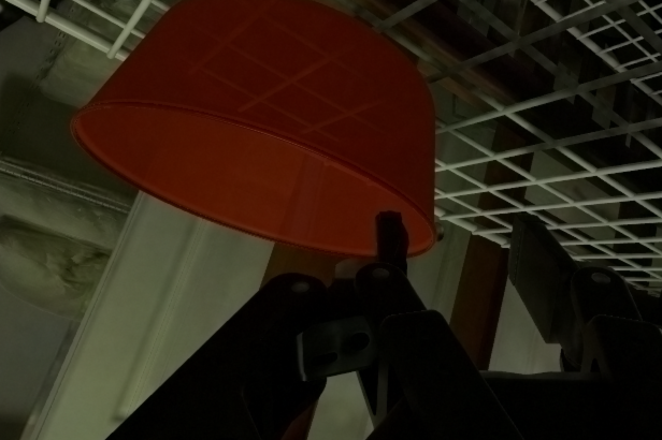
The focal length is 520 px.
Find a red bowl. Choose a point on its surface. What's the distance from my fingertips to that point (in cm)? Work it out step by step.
Where the fingertips would meet: at (453, 238), depth ≈ 16.9 cm
Red bowl: at (271, 152), depth ≈ 23.4 cm
Forward = object depth − fingertip depth = 23.4 − 16.9 = 6.5 cm
Right of the fingertips ≈ -7.0 cm
Down from the fingertips ≈ -2.8 cm
Straight-line distance = √(forward² + right² + down²) = √(6.5² + (-7.0)² + (-2.8)²) = 10.0 cm
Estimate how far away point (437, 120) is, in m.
0.193
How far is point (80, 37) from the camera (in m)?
0.205
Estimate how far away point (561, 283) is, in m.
0.131
